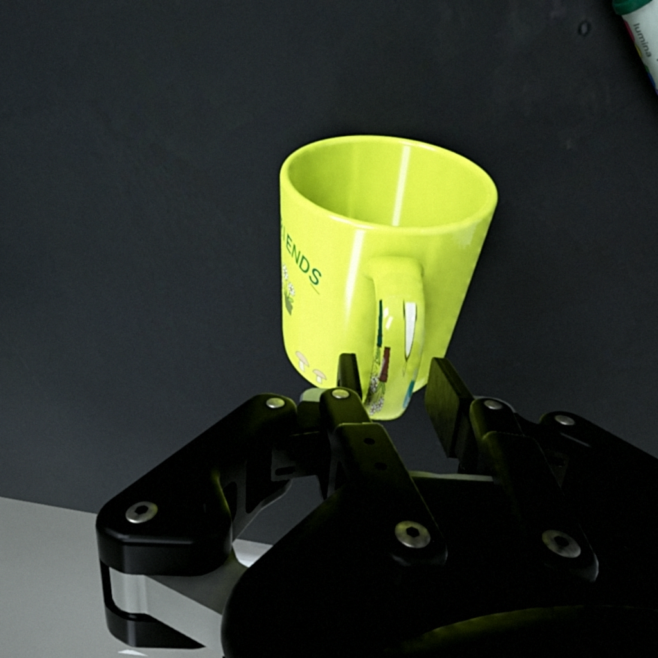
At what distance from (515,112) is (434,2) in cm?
5.8

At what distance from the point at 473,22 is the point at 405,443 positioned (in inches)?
11.93

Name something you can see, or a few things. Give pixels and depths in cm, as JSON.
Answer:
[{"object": "yellow cup", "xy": [412, 216], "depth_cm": 22.5}]

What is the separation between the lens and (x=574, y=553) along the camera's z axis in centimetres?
7.1

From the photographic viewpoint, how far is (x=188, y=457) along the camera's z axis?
0.10m

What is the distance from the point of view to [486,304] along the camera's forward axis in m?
0.27

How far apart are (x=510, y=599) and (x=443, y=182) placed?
17.6cm

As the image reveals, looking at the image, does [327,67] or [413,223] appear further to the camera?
[413,223]

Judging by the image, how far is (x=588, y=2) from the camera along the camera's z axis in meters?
0.17

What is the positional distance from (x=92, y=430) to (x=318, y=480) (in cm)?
33.8

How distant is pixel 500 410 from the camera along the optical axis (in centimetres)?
12.5

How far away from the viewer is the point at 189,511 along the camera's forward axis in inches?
3.22

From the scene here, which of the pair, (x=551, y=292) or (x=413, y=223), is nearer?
(x=413, y=223)

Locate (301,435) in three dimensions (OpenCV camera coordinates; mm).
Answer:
(-7, 29, 119)

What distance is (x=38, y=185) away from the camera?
0.765ft

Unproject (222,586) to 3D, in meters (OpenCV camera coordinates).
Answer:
(-0.018, 0.044, 0.075)

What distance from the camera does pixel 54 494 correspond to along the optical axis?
0.48 meters

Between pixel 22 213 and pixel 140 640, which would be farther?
pixel 22 213
